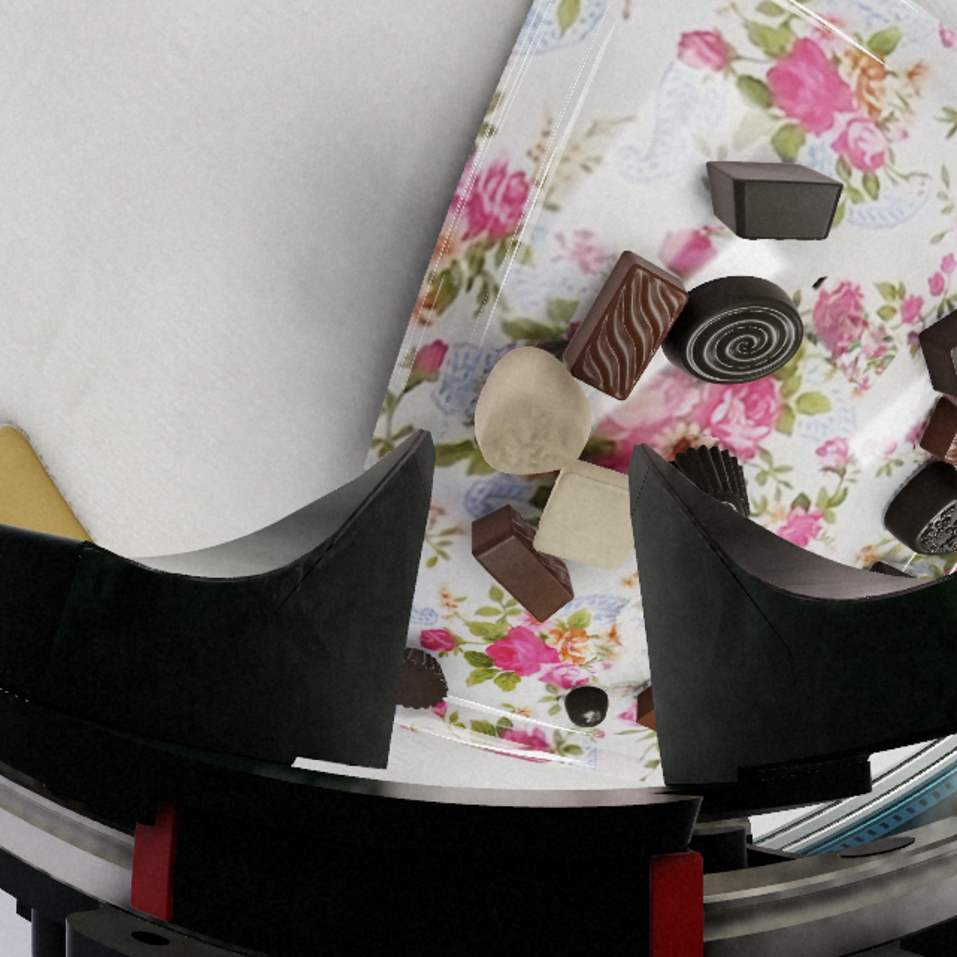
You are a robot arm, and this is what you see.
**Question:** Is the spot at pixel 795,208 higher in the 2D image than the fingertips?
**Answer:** Yes.

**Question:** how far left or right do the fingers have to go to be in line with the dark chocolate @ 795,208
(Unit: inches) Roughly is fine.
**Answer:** right by 2

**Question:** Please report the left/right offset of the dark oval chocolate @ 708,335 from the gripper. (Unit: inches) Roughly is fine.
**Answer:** right by 2

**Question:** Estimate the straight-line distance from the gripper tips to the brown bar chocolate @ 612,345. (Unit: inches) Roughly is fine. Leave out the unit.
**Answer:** 1

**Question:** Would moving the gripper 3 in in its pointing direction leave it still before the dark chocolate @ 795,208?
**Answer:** No.

